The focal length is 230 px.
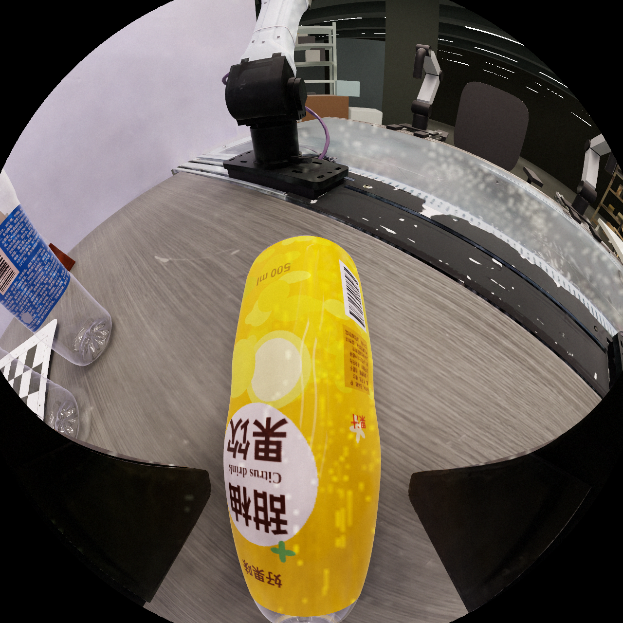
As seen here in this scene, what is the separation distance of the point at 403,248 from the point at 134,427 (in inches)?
10.32

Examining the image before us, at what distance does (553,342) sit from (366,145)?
1.517ft

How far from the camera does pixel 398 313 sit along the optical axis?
0.533 ft

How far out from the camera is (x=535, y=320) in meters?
0.15

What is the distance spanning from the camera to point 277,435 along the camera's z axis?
65mm

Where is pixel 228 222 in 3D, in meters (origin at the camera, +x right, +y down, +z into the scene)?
(-0.093, -0.099, 0.239)

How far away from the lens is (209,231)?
23.2cm

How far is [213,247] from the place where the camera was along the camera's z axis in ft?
0.70

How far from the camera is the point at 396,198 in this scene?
246 mm

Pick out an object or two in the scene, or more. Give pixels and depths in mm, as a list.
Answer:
- yellow bottle (320, 546): 45 mm

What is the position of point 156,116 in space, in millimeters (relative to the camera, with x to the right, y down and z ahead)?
(-324, -408, 292)

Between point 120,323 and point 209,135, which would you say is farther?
point 209,135

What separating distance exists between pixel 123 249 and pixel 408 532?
15.57 inches

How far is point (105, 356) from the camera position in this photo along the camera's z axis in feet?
0.48

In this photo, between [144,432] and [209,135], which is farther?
[209,135]

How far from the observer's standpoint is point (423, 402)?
125mm

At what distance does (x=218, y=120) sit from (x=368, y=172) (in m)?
0.42

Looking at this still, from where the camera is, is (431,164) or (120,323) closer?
(120,323)
